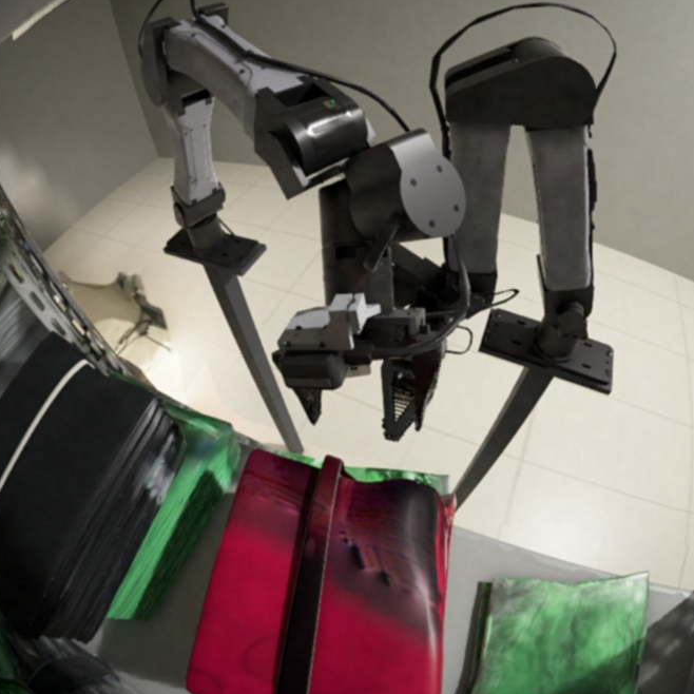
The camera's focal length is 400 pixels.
Prompt: Find the depth of the flat green rectangle seen at (482,620).
1) 32.7 cm
2) 16.8 cm
Response: 1

Prompt: What distance is there between pixel (603,372) and pixel (47,494)?
1) 35.9 cm
2) 65.1 cm
Response: 2

Prompt: Which of pixel (290,537) or pixel (390,688) is the shorter distance from the camera?
1) pixel (390,688)
2) pixel (290,537)
Response: 1

Prompt: is the camera less than 20 cm away from pixel (388,576)
1) No
2) Yes
Response: 1

Prompt: Please report the distance between the lens and pixel (603,372).
1) 80.9 cm
2) 225.3 cm
3) 135.0 cm
4) 48.5 cm
Response: 4

